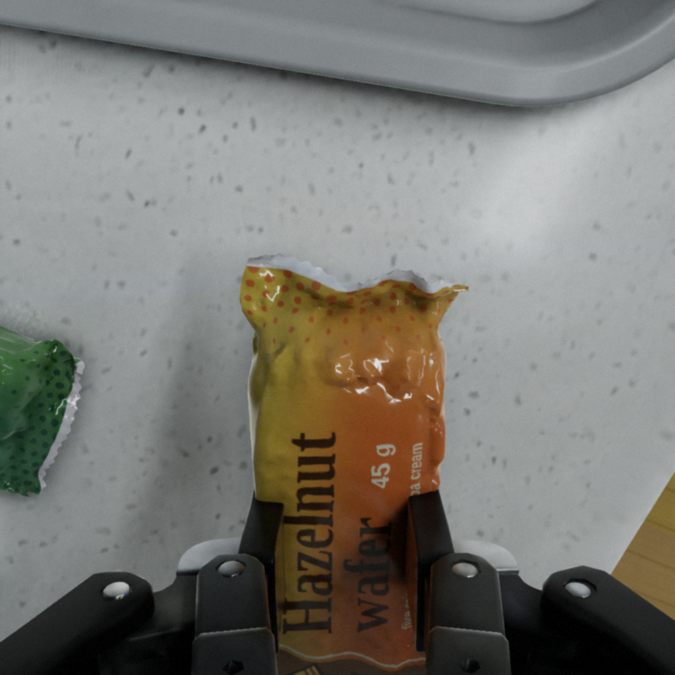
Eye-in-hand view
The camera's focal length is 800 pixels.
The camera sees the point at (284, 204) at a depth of 22 cm.
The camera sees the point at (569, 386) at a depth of 24 cm.
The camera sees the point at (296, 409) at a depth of 16 cm.
